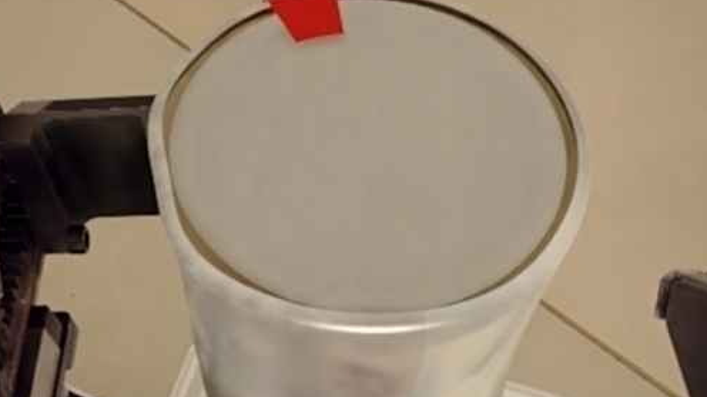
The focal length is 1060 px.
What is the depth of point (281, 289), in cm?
11.4
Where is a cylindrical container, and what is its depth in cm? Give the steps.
Position in the image: (317, 148)
Edge pixels: (159, 210), (564, 255)
Span in pixels = sqrt((564 - 159)^2 + (255 - 210)^2) = 407 px
Actual span: about 4.5 cm
Distance from the camera = focal length * actual span / span in pixels = 1060 * 4.5 / 407 = 11.7 cm
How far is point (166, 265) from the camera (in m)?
0.341
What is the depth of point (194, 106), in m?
0.128
